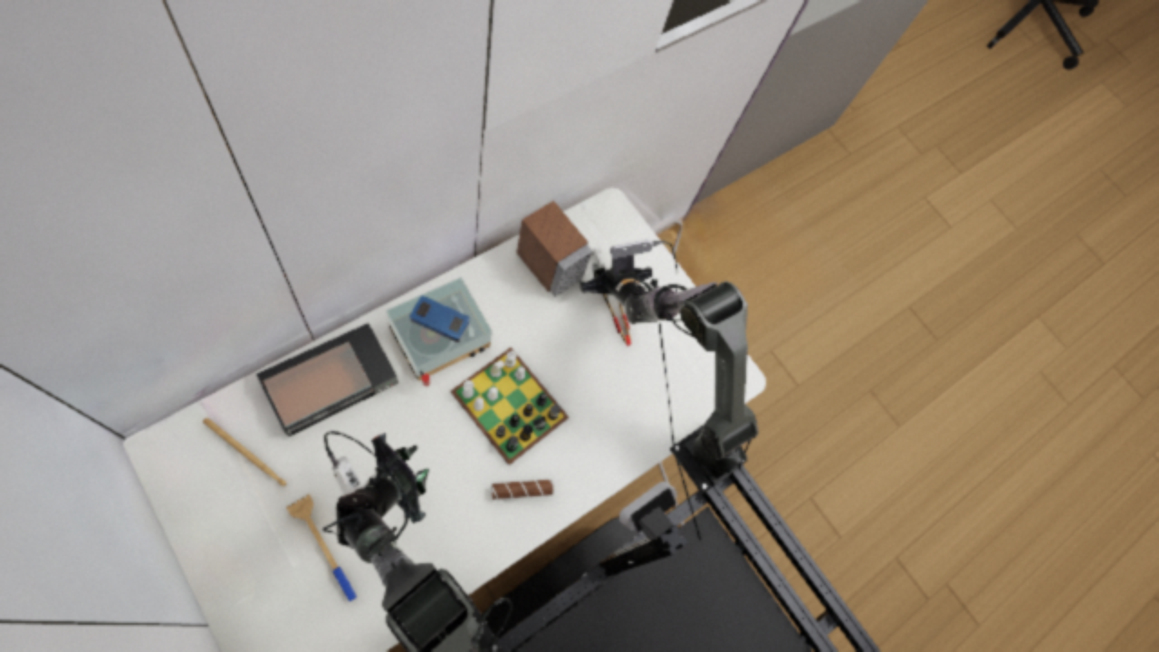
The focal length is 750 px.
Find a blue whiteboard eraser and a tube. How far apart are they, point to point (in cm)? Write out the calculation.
Blue whiteboard eraser: pixel (440, 316), depth ≈ 148.6 cm
Tube: pixel (526, 488), depth ≈ 147.4 cm
Difference across the image ≈ 37.9 cm
Depth difference = 148.6 - 147.4 = 1.2 cm
Total distance = sqrt(difference across the image^2 + depth difference^2) = sqrt(37.9^2 + 1.2^2) = 37.9 cm
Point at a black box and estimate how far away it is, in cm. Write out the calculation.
Location: (308, 402)
Edges: (271, 405), (383, 351)
Size in the image = sqrt((383 - 271)^2 + (405 - 351)^2) = 124 px
Actual size ≈ 23.3 cm
Distance from the camera = focal length * actual size / size in the image = 750 * 23.3 / 124 = 140.9 cm
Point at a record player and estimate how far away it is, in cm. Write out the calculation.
Location: (424, 348)
Edges: (402, 350), (479, 308)
Size in the image = sqrt((479 - 402)^2 + (350 - 308)^2) = 88 px
Actual size ≈ 17.7 cm
Distance from the camera = focal length * actual size / size in the image = 750 * 17.7 / 88 = 150.9 cm
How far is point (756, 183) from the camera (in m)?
2.803
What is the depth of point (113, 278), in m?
1.037
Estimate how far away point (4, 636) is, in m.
0.706
